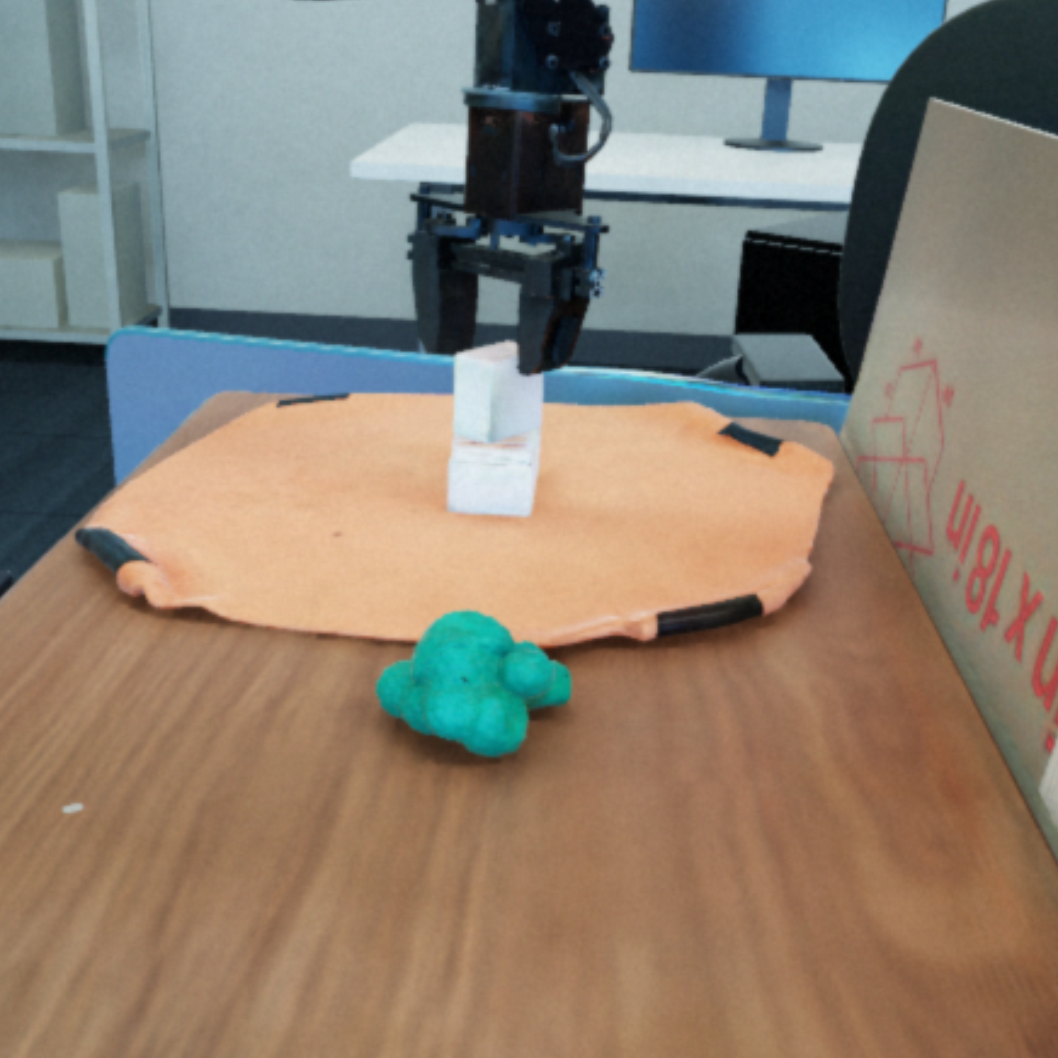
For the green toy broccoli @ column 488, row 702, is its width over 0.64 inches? Yes.
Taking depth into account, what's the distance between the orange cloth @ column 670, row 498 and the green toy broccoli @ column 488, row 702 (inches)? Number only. 9.4
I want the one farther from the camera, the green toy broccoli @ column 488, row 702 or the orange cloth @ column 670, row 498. orange cloth
